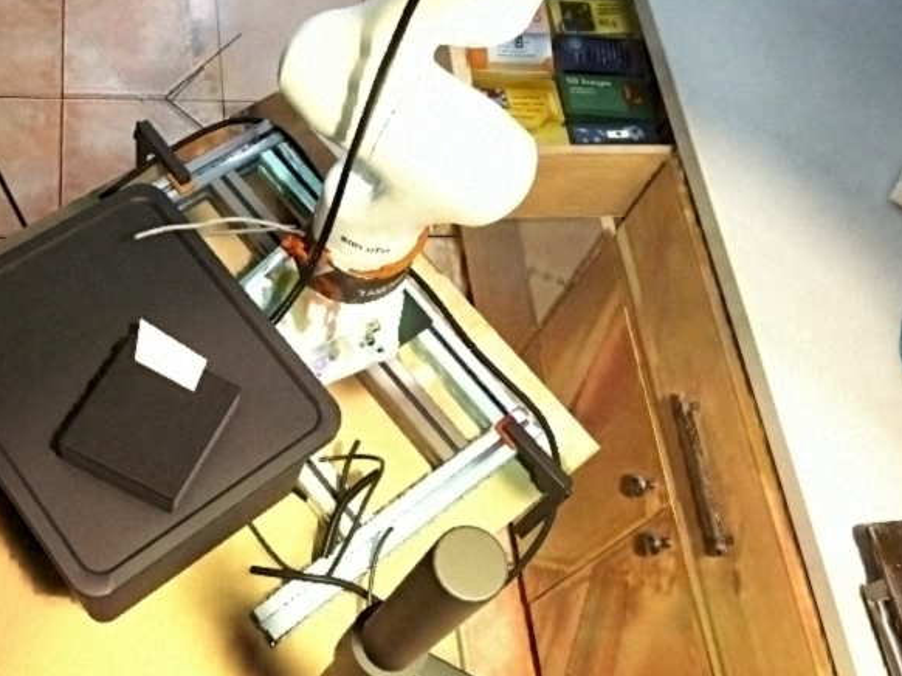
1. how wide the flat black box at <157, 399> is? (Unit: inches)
4.6
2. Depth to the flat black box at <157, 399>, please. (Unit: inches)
38.9
